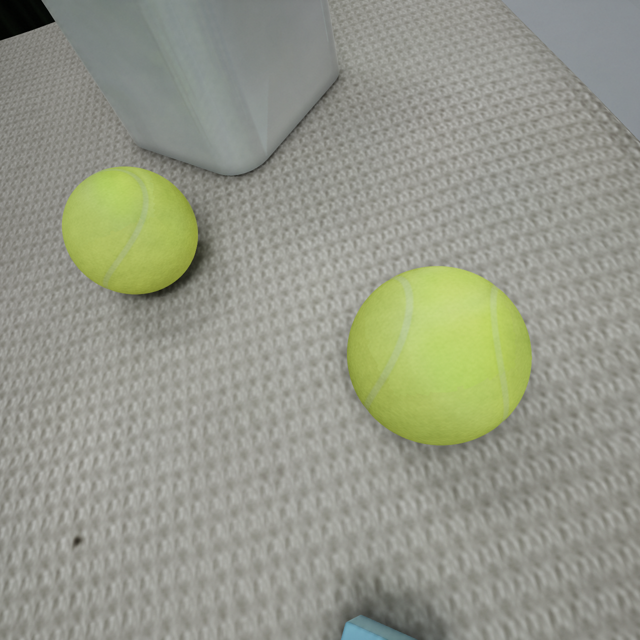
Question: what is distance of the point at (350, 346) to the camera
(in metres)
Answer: The point at (350, 346) sits about 0.16 metres away.

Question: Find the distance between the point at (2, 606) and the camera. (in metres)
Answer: Roughly 0.19 metres.

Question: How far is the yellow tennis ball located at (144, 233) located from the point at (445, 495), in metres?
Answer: Best guess: 0.18 metres.

